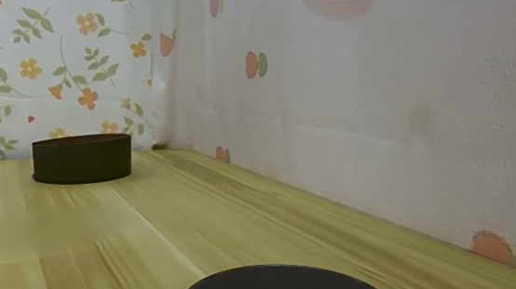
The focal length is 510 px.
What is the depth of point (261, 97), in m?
0.60
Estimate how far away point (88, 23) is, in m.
0.77
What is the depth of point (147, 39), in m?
0.79
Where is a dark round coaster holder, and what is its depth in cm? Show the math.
Pixel: (89, 152)
Endpoints: (33, 163), (131, 156)
Size in the image = √((131 − 33)² + (163 − 156)²) = 98 px
Physical size ≈ 11.1 cm
Distance = focal length × physical size / size in the image = 510 × 11.1 / 98 = 57.8 cm
